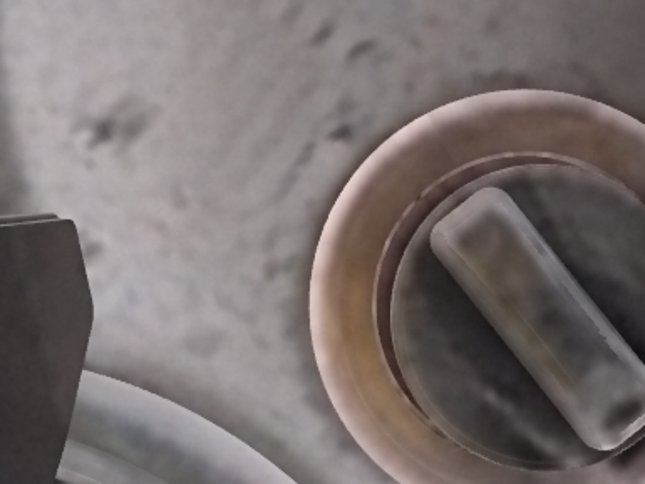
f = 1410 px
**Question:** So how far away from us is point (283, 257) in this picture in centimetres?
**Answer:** 18.0 cm

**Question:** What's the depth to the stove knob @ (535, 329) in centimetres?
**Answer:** 15.5 cm

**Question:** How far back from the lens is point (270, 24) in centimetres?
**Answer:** 18.0 cm

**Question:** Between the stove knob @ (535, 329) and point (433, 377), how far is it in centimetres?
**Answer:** 1.6 cm

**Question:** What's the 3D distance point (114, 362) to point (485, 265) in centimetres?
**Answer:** 5.2 cm

